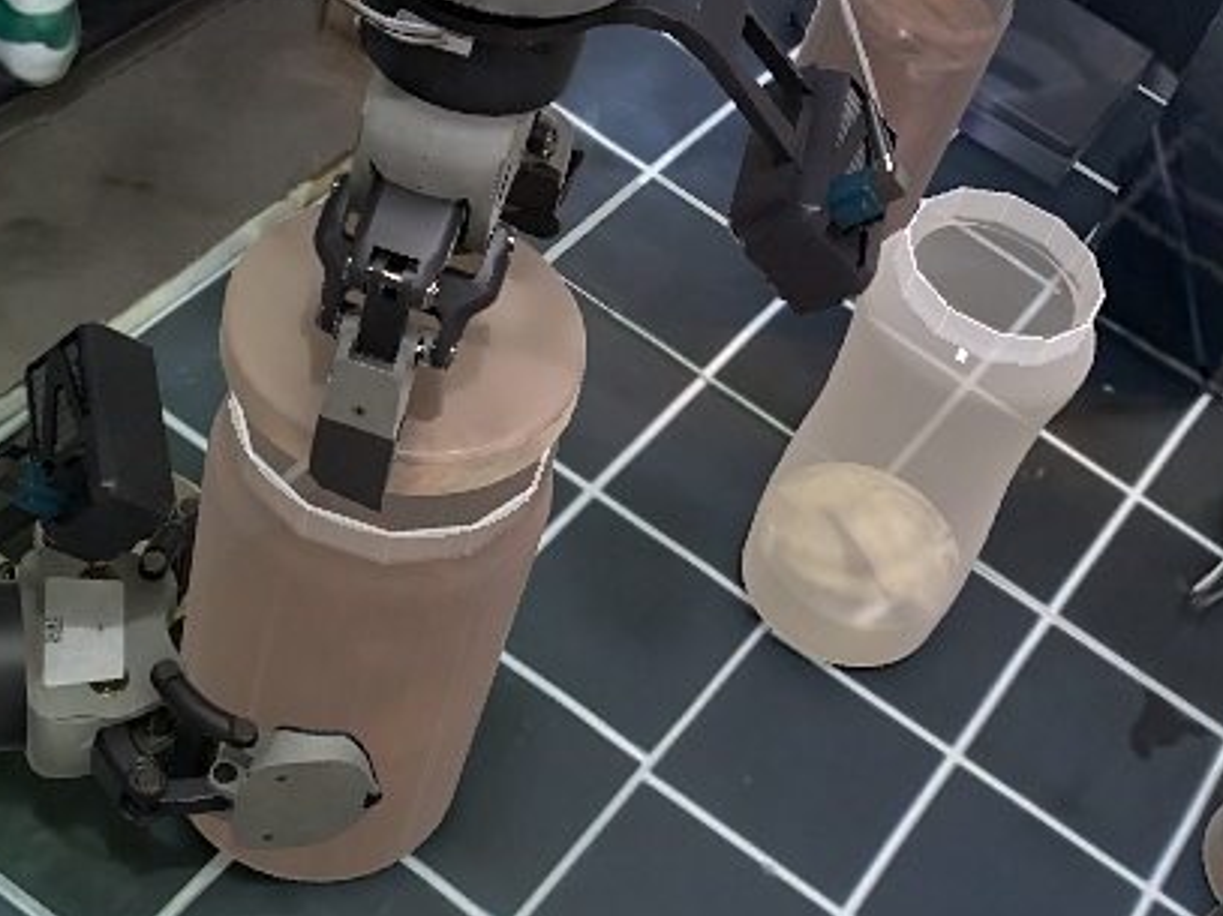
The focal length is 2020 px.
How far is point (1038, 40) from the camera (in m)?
1.16
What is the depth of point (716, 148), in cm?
106.6
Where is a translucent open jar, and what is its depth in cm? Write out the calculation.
Pixel: (866, 500)
Edge pixels: (818, 657), (1033, 205)
Size in pixels = sqrt((1033 - 818)^2 + (657 - 205)^2) = 501 px
Physical size ≈ 21.4 cm
Distance = focal length * physical size / size in pixels = 2020 * 21.4 / 501 = 86.3 cm
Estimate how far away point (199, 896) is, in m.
0.73
